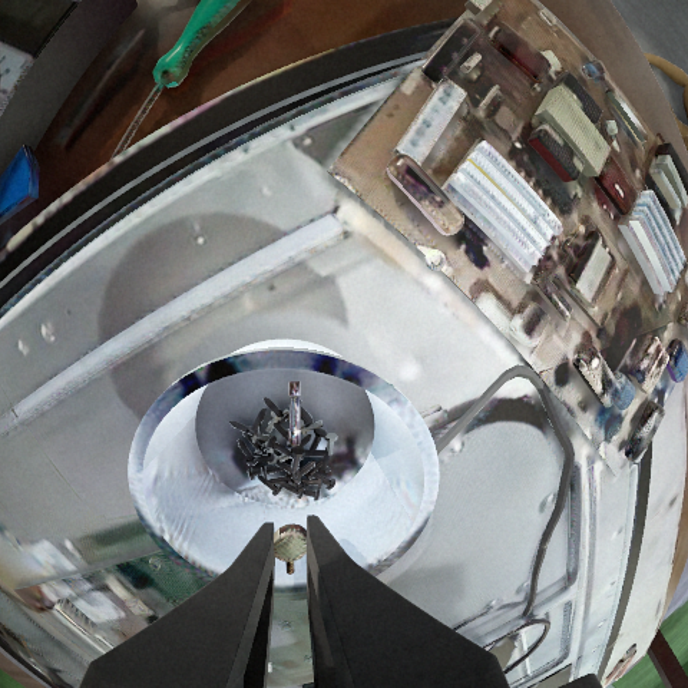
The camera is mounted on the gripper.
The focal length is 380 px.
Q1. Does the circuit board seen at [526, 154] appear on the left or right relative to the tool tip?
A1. Right.

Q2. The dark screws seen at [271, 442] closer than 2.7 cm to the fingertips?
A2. No.

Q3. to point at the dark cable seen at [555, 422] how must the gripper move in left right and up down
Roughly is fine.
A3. Right 13 cm and up 1 cm.

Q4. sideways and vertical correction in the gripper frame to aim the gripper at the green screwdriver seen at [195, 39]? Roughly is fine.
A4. Left 4 cm and up 18 cm.

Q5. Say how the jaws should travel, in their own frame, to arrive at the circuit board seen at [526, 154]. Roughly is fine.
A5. Right 10 cm, up 13 cm and forward 6 cm.

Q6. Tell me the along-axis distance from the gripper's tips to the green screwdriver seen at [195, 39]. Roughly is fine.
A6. 7 cm.

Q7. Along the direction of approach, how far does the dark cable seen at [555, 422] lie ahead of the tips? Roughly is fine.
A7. 5 cm.

